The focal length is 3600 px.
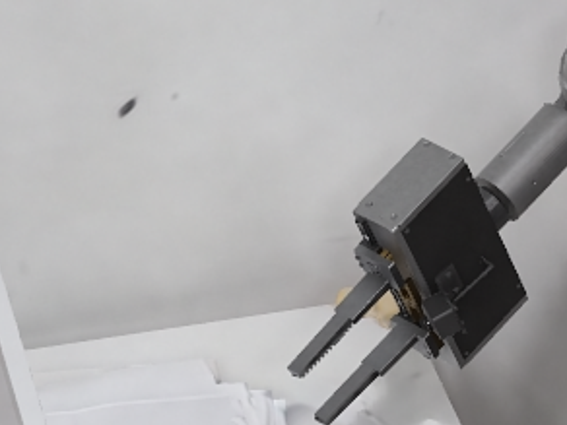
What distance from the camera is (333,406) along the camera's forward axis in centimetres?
257.3

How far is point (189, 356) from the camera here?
9.122 feet

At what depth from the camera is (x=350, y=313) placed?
2546mm

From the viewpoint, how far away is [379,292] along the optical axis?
255.0 cm

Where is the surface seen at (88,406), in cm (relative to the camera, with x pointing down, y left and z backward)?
(14.6, 14.7, -270.3)

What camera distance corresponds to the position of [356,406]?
2723 millimetres

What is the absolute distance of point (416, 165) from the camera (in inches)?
100.47

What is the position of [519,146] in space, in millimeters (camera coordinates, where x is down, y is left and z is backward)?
(-48, -171, -2613)

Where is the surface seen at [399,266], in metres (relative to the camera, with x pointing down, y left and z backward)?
(0.039, -0.082, -2.561)

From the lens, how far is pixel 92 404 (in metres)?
2.710

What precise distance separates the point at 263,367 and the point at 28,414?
90.6 centimetres

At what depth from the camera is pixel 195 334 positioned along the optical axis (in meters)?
2.804

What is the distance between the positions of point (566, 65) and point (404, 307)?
0.689 feet

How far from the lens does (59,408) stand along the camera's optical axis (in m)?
2.702
